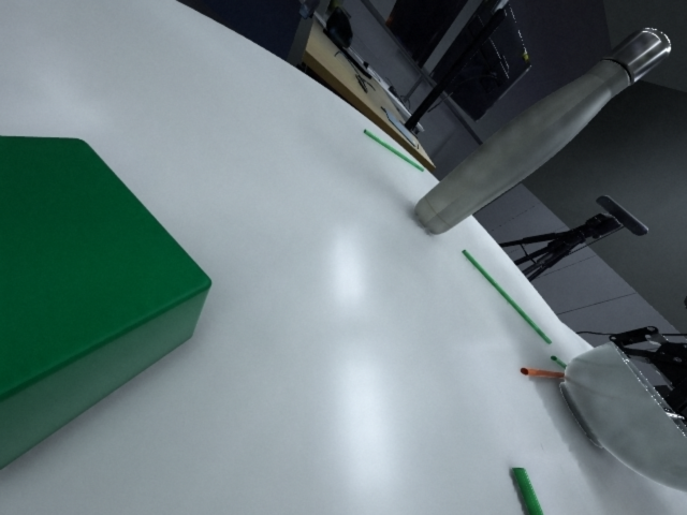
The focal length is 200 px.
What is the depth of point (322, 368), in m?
0.10
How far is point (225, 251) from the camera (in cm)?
10.7
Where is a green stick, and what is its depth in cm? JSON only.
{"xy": [520, 475], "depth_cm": 14.1}
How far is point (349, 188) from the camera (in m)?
0.24
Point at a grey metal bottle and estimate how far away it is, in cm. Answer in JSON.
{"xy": [493, 165], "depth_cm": 24.5}
